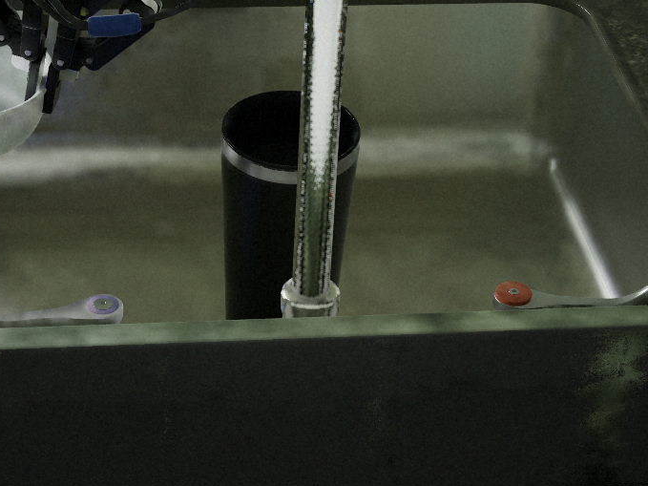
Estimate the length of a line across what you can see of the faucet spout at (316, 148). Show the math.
Real size ≈ 1.8 cm
Opposite edges: (298, 147), (337, 150)
Size in the image = sqrt((337 - 298)^2 + (150 - 147)^2) = 39 px
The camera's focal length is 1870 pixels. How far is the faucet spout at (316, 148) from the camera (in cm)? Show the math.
Distance from the camera = focal length * real size / size in the image = 1870 * 1.8 / 39 = 86.3 cm
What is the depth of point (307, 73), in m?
0.84
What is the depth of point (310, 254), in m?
0.89
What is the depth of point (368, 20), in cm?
134.9
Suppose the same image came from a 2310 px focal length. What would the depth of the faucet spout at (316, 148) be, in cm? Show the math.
Distance from the camera = focal length * real size / size in the image = 2310 * 1.8 / 39 = 106.6 cm
